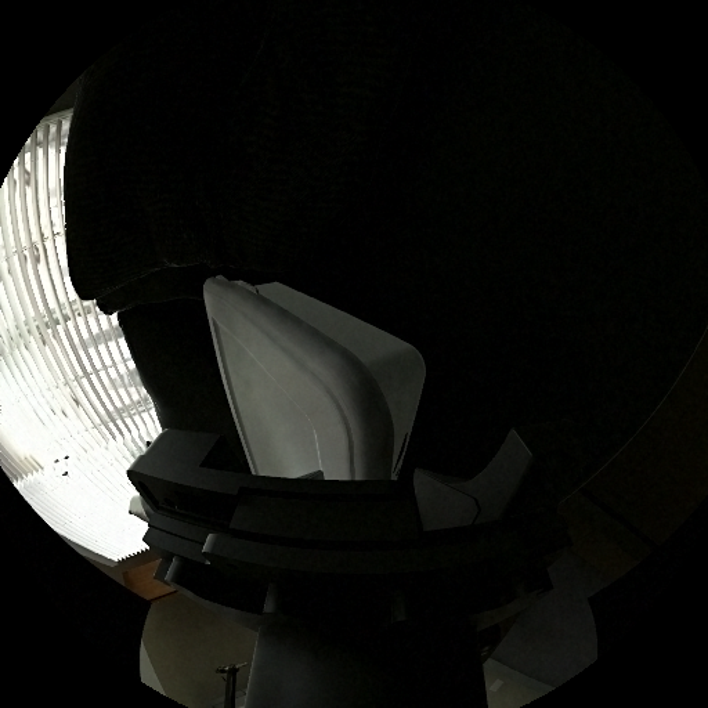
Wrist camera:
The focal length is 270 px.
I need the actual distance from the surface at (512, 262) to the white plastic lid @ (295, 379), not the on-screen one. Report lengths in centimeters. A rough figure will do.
About 19 cm
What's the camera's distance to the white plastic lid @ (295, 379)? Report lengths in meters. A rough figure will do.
About 0.18 m
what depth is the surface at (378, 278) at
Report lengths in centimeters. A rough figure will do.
About 29 cm
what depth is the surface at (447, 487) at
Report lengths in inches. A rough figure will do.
About 3 in
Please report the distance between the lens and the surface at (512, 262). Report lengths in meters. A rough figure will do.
About 0.18 m
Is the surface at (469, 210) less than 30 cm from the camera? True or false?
True
